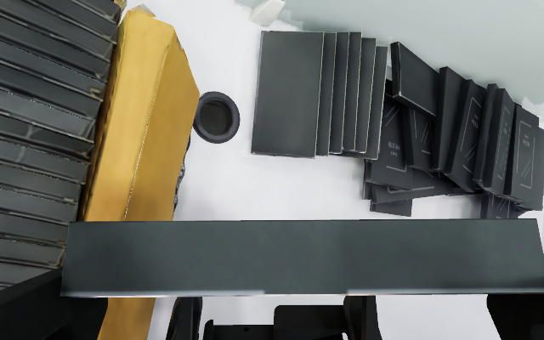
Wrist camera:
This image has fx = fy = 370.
- dist point (2, 195) to the heaped black box at (503, 140)?
- About 761 mm
- Let me check the distance from point (23, 144) to point (506, 36).
- About 601 mm
- Compute the depth of point (506, 36) in camera coordinates.
- About 532 mm
